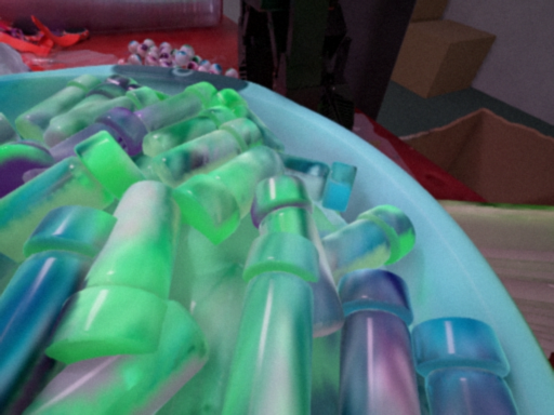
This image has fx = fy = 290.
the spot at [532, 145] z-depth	58 cm
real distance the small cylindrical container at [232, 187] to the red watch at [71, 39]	57 cm
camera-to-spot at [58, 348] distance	5 cm
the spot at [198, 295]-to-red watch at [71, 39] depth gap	40 cm
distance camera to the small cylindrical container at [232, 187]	9 cm
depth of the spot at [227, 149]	12 cm
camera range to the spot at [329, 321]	7 cm
